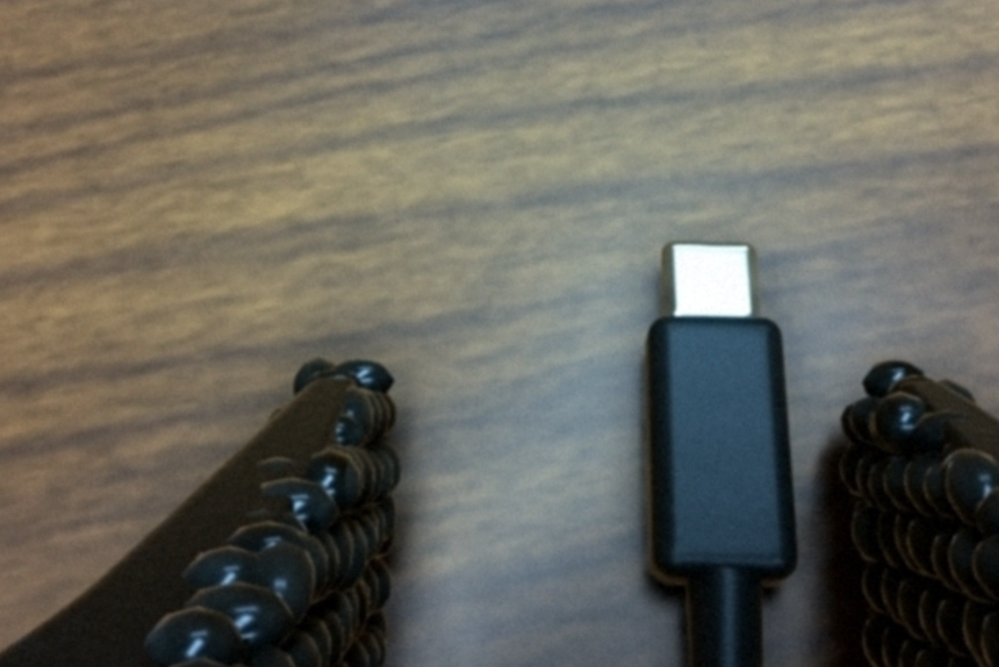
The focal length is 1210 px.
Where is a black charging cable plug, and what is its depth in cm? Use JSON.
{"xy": [698, 525], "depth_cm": 9.2}
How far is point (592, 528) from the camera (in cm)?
9.9
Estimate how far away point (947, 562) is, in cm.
7.1
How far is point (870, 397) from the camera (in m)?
0.091
